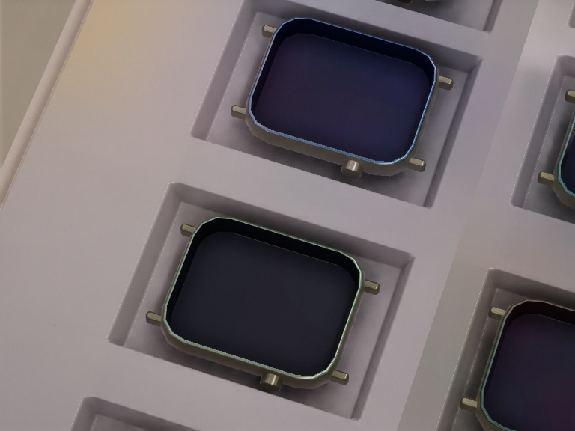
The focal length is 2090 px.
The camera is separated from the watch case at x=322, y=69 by 57 centimetres.
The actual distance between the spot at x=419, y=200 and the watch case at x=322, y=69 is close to 5 centimetres.
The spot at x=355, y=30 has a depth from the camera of 57 centimetres.
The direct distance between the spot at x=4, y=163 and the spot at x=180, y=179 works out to 5 centimetres.
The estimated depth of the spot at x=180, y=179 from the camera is 55 centimetres.
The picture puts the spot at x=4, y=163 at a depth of 57 centimetres.
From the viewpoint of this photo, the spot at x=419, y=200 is 56 centimetres away.
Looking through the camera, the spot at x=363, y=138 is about 56 centimetres away.
